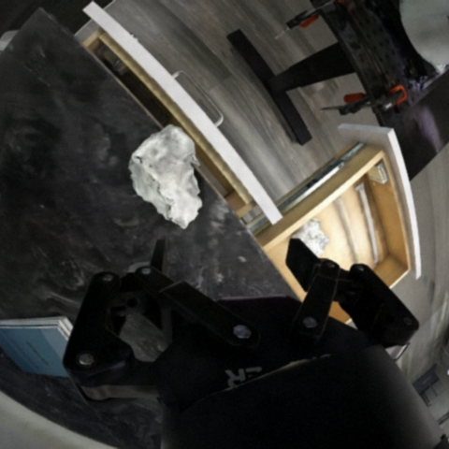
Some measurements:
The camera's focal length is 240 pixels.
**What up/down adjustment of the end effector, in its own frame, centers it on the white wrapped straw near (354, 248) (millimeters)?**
In the gripper's frame, the vertical correction needed to align with the white wrapped straw near (354, 248) is 140mm down.

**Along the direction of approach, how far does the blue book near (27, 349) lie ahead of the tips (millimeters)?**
That'd be 81mm.

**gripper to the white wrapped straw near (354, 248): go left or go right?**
Looks like right.

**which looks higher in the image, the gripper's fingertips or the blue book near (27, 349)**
The gripper's fingertips are higher in the image.

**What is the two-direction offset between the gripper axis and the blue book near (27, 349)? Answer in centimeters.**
The sideways and vertical offset from the gripper's axis to the blue book near (27, 349) is 34.6cm to the left and 27.2cm down.

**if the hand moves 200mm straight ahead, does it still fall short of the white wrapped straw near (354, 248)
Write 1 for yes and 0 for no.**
1

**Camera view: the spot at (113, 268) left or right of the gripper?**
The answer is left.

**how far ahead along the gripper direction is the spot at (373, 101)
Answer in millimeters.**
201mm.

